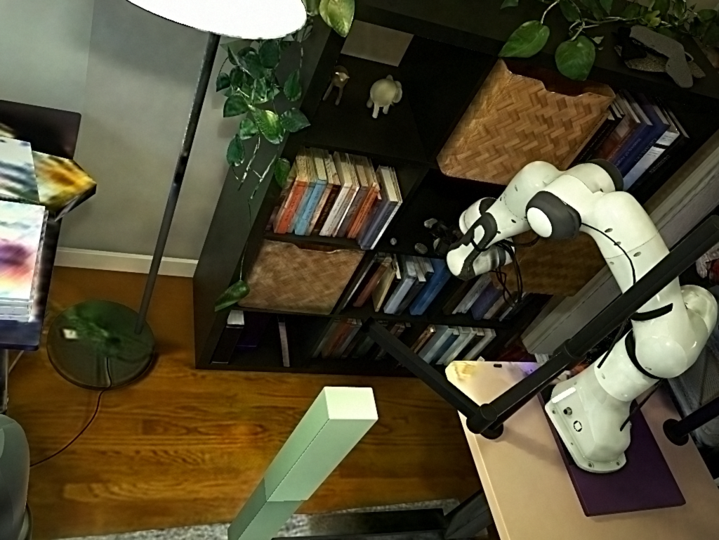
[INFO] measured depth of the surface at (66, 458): 2.06m
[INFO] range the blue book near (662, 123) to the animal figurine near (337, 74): 0.86m
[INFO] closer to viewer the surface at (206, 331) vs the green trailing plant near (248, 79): The green trailing plant near (248, 79)
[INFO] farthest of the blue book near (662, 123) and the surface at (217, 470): The surface at (217, 470)
